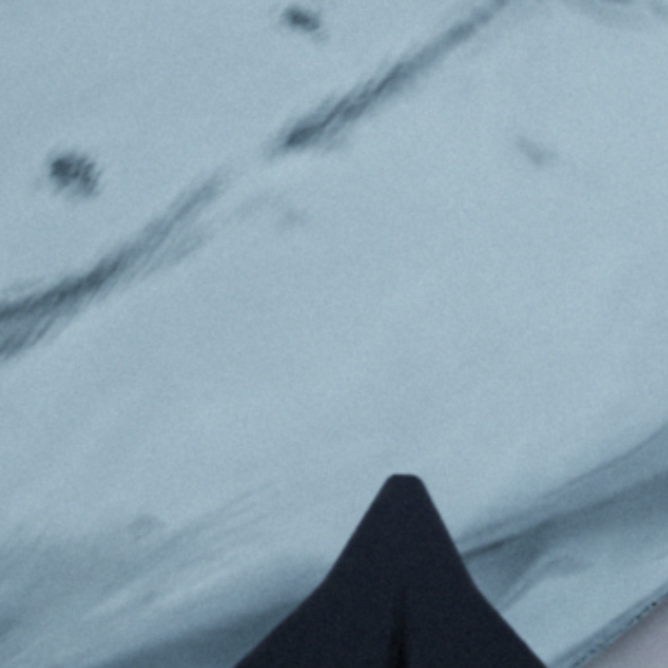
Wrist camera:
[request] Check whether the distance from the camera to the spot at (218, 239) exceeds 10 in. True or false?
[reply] False
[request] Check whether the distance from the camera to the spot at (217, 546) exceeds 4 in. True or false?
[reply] True
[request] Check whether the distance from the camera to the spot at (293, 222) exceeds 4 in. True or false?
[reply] True
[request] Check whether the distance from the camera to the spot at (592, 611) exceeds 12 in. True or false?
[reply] False
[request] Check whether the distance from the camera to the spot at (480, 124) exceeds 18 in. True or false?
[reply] False
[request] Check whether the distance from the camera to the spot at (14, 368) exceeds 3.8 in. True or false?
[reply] True
